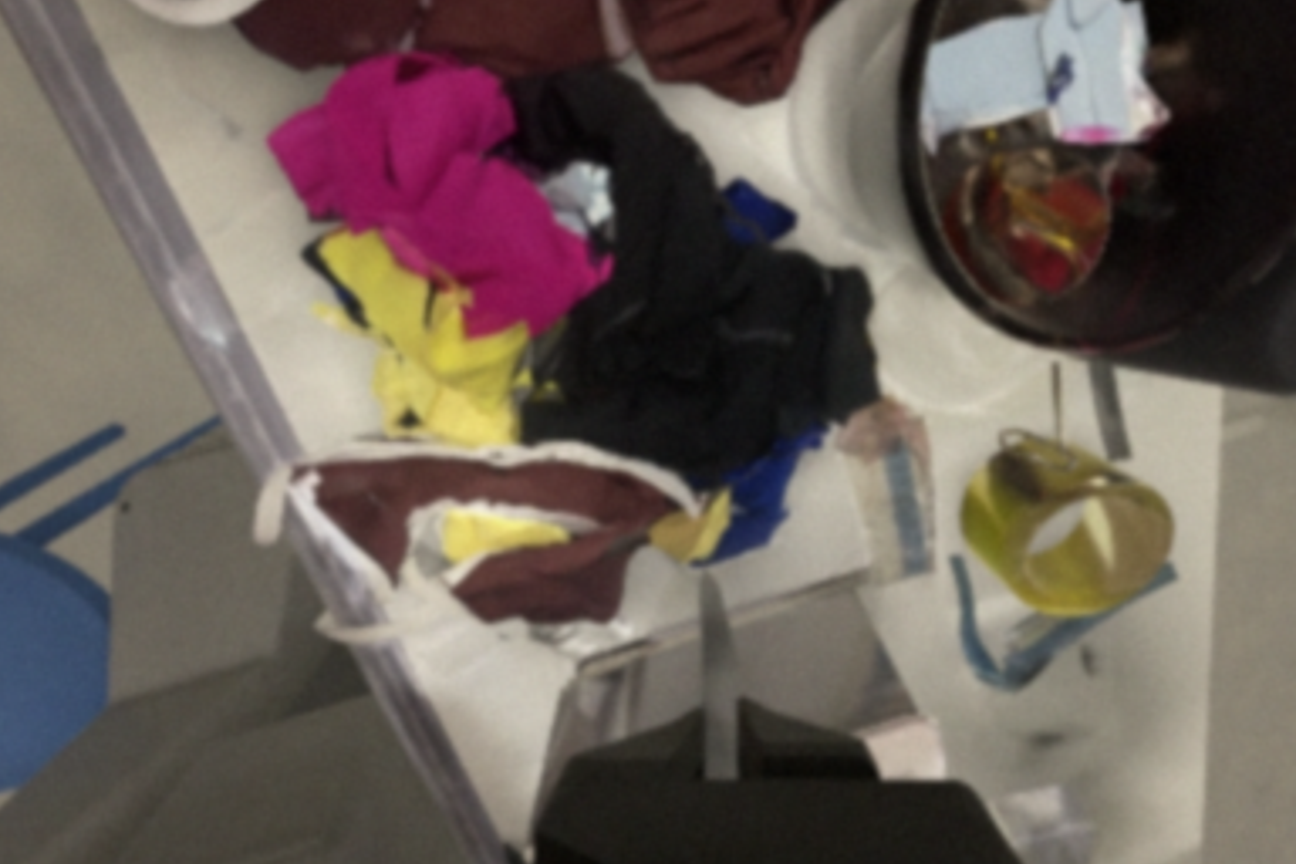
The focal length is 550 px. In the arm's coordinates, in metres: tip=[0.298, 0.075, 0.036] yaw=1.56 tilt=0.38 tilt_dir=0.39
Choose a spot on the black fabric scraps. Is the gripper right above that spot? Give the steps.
Black fabric scraps: pixel (700, 393)
Where the gripper would land: (687, 509)
Gap right in the image ≈ 0.003 m
Gap up in the image ≈ 0.075 m
Image right, in the arm's axes = (cos(yaw), sin(yaw)) = (cos(1.56), sin(1.56)) = (0.011, 1.000)
Image up, in the arm's axes = (-sin(yaw), cos(yaw)) = (-1.000, 0.011)
Move = gap right · image right + gap up · image up = 0.003 · (0.011, 1.000) + 0.075 · (-1.000, 0.011) = (-0.075, 0.004) m
Goal = tip + move = (0.298, 0.075) + (-0.075, 0.004) = (0.223, 0.079) m
Length of the move = √((-0.075)² + 0.004²) = 0.075 m
Lined up (within 0.02 m)? 0.075 ≥ 0.02, so no
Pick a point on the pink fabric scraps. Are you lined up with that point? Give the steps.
Pink fabric scraps: pixel (433, 119)
Where the gripper would land: (687, 509)
Gap right in the image ≈ -0.093 m
Gap up in the image ≈ 0.178 m
Image right, in the arm's axes = (cos(yaw), sin(yaw)) = (cos(1.56), sin(1.56)) = (0.011, 1.000)
Image up, in the arm's axes = (-sin(yaw), cos(yaw)) = (-1.000, 0.011)
Move = gap right · image right + gap up · image up = -0.093 · (0.011, 1.000) + 0.178 · (-1.000, 0.011) = (-0.179, -0.091) m
Goal = tip + move = (0.298, 0.075) + (-0.179, -0.091) = (0.119, -0.016) m
Length of the move = √((-0.179)² + (-0.091)²) = 0.201 m
Lined up (within 0.02 m)? 0.201 ≥ 0.02, so no
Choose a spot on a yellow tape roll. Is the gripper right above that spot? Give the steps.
Yellow tape roll: pixel (997, 494)
Where the gripper would land: (687, 509)
Gap right in the image ≈ 0.176 m
Gap up in the image ≈ -0.009 m, ignoring height (the point only appears above the landing spot because of the viewpoint)
Image right, in the arm's axes = (cos(yaw), sin(yaw)) = (cos(1.56), sin(1.56)) = (0.011, 1.000)
Image up, in the arm's axes = (-sin(yaw), cos(yaw)) = (-1.000, 0.011)
Move = gap right · image right + gap up · image up = 0.176 · (0.011, 1.000) + (-0.009) · (-1.000, 0.011) = (0.011, 0.176) m
Goal = tip + move = (0.298, 0.075) + (0.011, 0.176) = (0.309, 0.251) m
Length of the move = √(0.011² + 0.176²) = 0.176 m
Lined up (within 0.02 m)? 0.176 ≥ 0.02, so no
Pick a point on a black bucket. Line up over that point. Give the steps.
Black bucket: pixel (1284, 92)
Where the gripper would land: (687, 509)
Gap right in the image ≈ 0.209 m
Gap up in the image ≈ 0.186 m
Image right, in the arm's axes = (cos(yaw), sin(yaw)) = (cos(1.56), sin(1.56)) = (0.011, 1.000)
Image up, in the arm's axes = (-sin(yaw), cos(yaw)) = (-1.000, 0.011)
Move = gap right · image right + gap up · image up = 0.209 · (0.011, 1.000) + 0.186 · (-1.000, 0.011) = (-0.184, 0.211) m
Goal = tip + move = (0.298, 0.075) + (-0.184, 0.211) = (0.114, 0.286) m
Length of the move = √((-0.184)² + 0.211²) = 0.280 m
Lined up before the move (within 0.02 m)? 0.280 ≥ 0.02, so no
